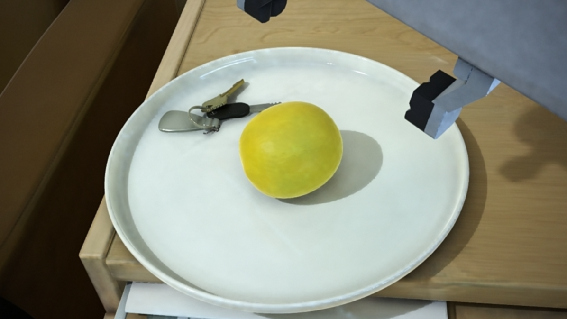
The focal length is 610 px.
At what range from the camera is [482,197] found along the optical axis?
440mm

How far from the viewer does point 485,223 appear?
0.423 m

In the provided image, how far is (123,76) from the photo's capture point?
0.688m

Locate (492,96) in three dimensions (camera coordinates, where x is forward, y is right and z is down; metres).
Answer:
(0.518, 0.177, -0.053)

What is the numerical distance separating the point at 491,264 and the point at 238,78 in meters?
0.268

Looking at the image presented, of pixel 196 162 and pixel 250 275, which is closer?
pixel 250 275

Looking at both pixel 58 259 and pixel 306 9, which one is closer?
pixel 58 259

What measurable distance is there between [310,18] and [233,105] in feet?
0.543

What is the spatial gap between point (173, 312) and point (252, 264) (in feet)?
0.222

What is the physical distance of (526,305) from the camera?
1.311ft

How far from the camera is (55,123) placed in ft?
1.929

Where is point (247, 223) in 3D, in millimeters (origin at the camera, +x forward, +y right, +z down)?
(427, -25, 44)

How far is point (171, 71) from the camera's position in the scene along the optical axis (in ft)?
1.858

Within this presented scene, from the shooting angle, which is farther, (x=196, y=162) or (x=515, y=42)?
(x=196, y=162)

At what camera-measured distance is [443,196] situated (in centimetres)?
43.2

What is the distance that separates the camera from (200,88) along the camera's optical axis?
21.11 inches

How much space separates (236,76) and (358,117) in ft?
0.397
